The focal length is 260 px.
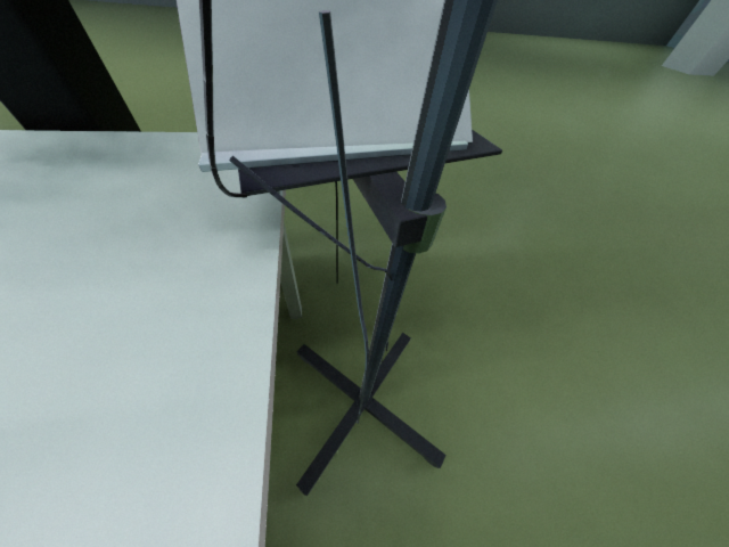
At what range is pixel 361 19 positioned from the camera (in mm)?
336

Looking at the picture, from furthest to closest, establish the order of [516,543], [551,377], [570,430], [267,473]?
[551,377]
[570,430]
[516,543]
[267,473]

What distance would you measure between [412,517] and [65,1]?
153.5cm

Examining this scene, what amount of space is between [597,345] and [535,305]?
0.942 feet

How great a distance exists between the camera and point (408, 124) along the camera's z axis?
0.355m

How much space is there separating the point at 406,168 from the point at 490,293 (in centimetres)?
117.8

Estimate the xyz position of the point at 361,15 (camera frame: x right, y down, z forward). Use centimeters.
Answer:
(-0.4, -33.2, 33.6)

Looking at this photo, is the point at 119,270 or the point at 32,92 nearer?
the point at 119,270

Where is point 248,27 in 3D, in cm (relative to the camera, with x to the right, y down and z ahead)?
(-14.1, -30.0, 31.8)

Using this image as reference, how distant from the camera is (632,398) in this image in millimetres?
1045

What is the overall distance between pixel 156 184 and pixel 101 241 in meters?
0.151

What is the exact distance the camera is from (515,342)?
1165 millimetres

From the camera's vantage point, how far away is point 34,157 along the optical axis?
50.0cm

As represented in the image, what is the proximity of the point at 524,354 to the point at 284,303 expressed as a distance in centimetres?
108.8

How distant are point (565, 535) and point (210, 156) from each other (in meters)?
1.252

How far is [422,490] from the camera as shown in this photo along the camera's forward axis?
2.663ft

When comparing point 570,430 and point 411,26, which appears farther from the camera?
point 570,430

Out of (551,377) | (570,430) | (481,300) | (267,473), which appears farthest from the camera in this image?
(481,300)

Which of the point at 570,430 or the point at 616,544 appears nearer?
the point at 616,544

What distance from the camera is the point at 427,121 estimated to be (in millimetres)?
223

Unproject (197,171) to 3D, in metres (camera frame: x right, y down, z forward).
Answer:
(-0.328, -0.200, 0.512)

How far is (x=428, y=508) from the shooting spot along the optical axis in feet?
2.577

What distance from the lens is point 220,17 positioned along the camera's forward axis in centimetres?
31.3
